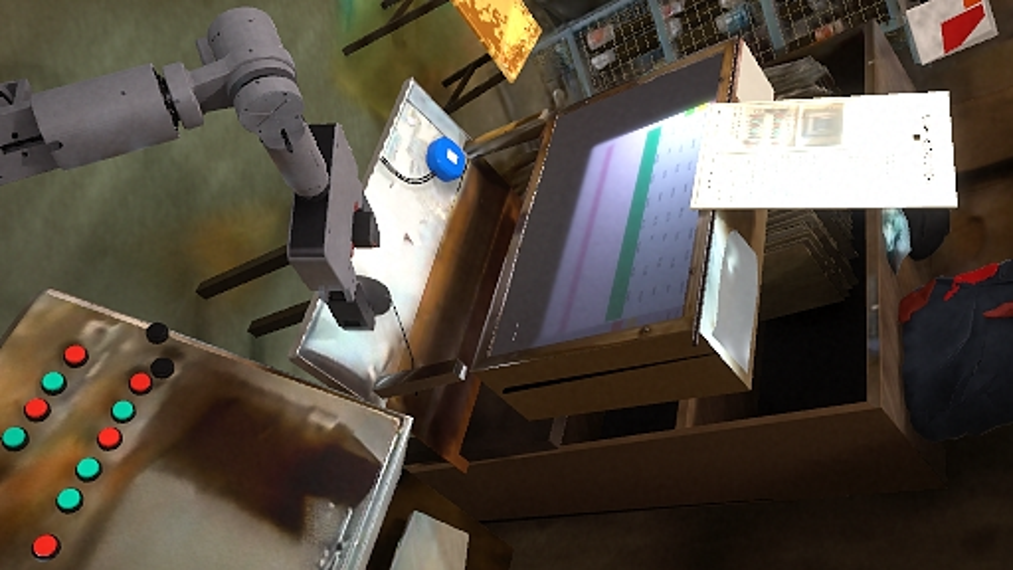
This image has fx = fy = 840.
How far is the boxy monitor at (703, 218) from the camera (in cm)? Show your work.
Real size ~ 61.7 cm
Endpoints: (508, 245), (955, 184)
Apparent size = sqrt((955 - 508)**2 + (245 - 184)**2) = 451 px
Distance from the camera = focal length * real size / apparent size = 840 * 61.7 / 451 = 114.9 cm
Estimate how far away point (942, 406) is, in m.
1.669
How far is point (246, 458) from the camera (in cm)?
97.4
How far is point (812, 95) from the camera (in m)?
2.395
